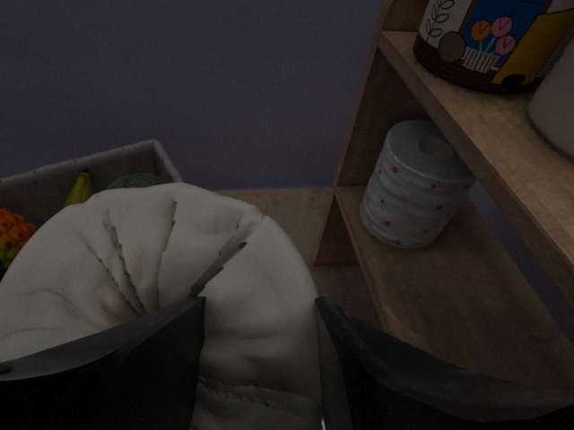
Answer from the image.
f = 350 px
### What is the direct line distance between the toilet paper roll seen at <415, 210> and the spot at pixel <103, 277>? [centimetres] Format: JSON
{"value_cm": 34.4}

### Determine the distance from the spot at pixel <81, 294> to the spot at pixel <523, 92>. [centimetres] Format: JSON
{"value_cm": 32.8}

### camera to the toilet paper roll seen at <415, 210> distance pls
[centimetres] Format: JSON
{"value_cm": 39.0}

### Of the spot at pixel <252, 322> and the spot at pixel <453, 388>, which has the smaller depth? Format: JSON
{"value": "spot at pixel <453, 388>"}

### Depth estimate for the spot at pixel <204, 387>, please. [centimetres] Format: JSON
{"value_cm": 10.1}

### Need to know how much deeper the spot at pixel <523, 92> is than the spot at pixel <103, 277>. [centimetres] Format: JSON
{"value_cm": 16.4}

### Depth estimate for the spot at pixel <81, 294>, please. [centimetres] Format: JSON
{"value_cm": 11.0}

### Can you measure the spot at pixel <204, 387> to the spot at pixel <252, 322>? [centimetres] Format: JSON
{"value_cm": 2.3}

